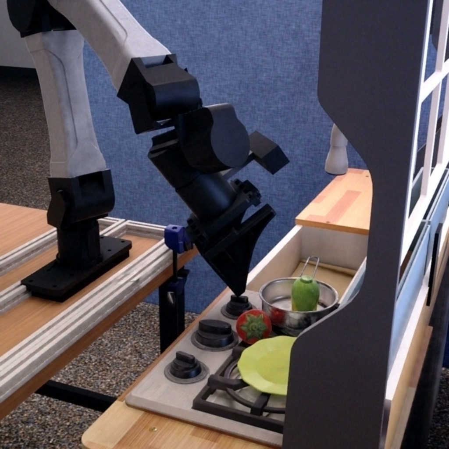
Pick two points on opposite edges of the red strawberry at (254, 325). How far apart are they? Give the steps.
True size ~ 4.1 cm
Edges: (237, 333), (269, 319)
Size in the image = sqrt((269 - 237)**2 + (333 - 319)**2) = 35 px
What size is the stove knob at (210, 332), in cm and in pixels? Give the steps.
True size ~ 4.6 cm
Edges: (196, 331), (234, 335)
Size in the image = sqrt((234 - 196)**2 + (335 - 331)**2) = 38 px
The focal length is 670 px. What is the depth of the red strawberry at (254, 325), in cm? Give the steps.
Depth = focal length * true size / size in the image = 670 * 4.1 / 35 = 78.5 cm
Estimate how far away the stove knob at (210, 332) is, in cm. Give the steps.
Depth = focal length * true size / size in the image = 670 * 4.6 / 38 = 81.1 cm
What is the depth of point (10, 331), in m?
0.856
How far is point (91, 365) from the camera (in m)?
1.749
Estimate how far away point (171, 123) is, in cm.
76.5
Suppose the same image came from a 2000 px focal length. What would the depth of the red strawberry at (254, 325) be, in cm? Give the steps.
Depth = focal length * true size / size in the image = 2000 * 4.1 / 35 = 234.3 cm
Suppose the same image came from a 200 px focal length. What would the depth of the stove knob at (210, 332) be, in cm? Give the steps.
Depth = focal length * true size / size in the image = 200 * 4.6 / 38 = 24.2 cm
